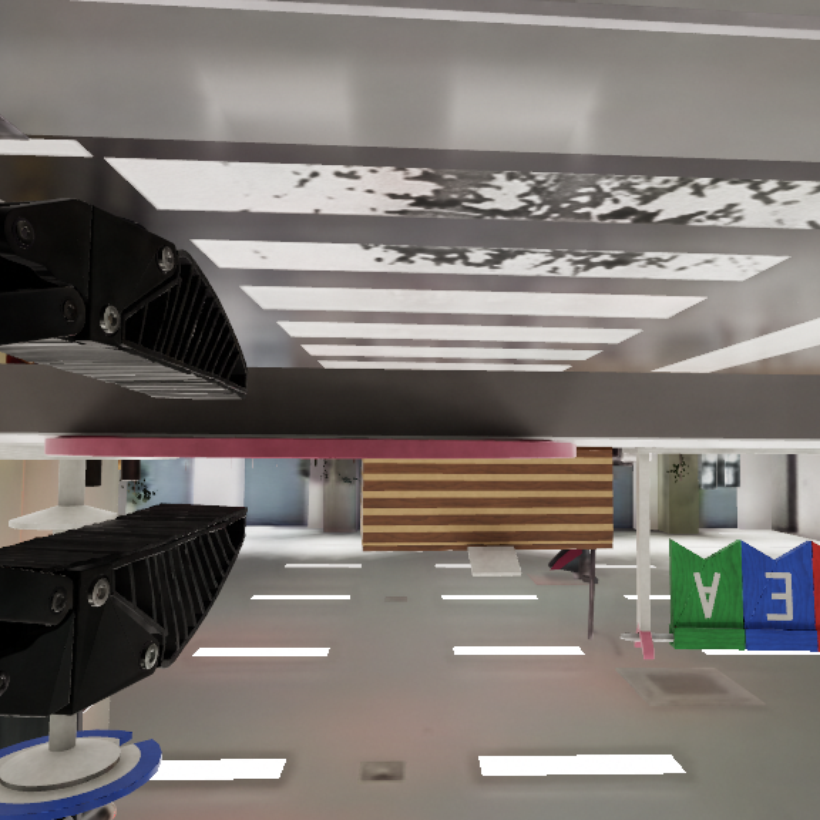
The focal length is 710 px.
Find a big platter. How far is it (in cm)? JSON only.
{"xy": [209, 443], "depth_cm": 20.9}
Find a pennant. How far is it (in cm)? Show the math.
Pixel: (712, 600)
Endpoints: (707, 556), (707, 648)
Size in the image = 648 − 556 = 92 px
Real size ≈ 7.0 cm
Distance from the camera = focal length × real size / size in the image = 710 × 7.0 / 92 = 54.0 cm
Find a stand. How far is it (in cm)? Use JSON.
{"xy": [83, 763], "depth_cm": 51.5}
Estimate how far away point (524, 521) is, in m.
0.547
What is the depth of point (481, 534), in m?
0.543
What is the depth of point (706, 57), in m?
1.354
